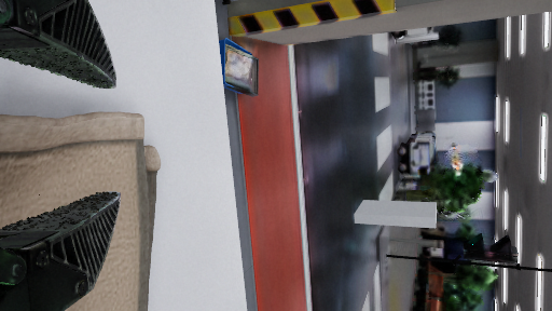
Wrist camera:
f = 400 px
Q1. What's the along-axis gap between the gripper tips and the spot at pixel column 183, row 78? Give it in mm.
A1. 124 mm

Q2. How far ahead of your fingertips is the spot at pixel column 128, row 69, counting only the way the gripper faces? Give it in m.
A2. 0.068 m

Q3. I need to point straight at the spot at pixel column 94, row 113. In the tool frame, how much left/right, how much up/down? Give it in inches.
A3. left by 0.7 in and up by 0.5 in

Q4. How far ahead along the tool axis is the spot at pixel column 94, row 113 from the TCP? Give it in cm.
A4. 1.6 cm

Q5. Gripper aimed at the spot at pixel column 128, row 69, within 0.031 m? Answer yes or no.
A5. no

